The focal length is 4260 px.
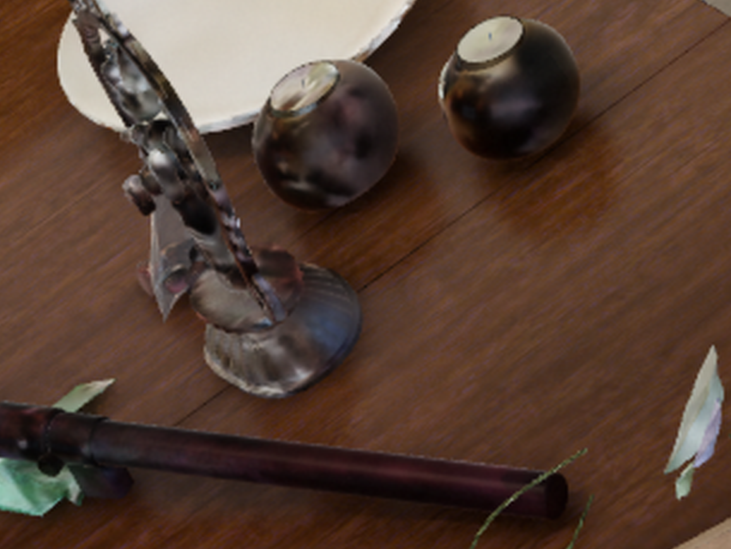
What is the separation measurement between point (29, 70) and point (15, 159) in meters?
0.078

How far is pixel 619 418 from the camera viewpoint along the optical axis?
1951mm

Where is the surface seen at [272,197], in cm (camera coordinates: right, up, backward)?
(-4.8, 3.9, -218.0)

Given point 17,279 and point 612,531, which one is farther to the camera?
point 17,279

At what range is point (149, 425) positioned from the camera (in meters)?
2.013

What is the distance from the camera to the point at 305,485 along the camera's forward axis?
196.5cm

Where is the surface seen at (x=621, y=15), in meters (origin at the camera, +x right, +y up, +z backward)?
(0.131, 0.132, -2.182)

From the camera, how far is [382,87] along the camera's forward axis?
2142 millimetres

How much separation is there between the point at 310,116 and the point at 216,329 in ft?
0.407

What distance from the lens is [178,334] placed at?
6.969 feet

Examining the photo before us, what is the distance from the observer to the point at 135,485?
80.63 inches

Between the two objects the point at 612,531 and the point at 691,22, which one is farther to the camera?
the point at 691,22

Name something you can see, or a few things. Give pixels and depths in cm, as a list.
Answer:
- dark round candle holder (315, 82): 213.6 cm
- dark long rod (89, 454): 201.8 cm
- dark metal statue (312, 310): 206.0 cm

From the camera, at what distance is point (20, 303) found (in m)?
2.195

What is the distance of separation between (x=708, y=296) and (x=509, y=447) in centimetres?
11.9

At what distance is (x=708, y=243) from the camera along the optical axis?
2.020m

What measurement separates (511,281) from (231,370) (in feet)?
0.469
